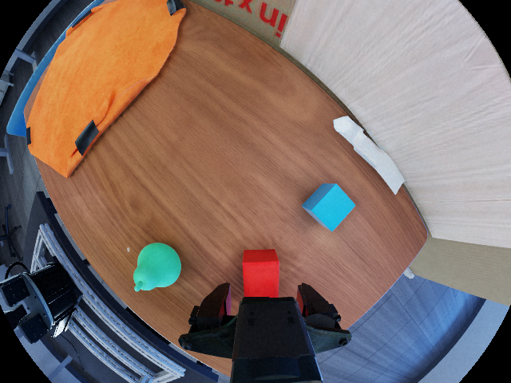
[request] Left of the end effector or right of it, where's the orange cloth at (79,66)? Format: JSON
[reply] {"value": "left"}
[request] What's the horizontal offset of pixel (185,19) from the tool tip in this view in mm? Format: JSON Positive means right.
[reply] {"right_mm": -92}
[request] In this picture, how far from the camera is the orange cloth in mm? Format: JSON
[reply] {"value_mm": 152}
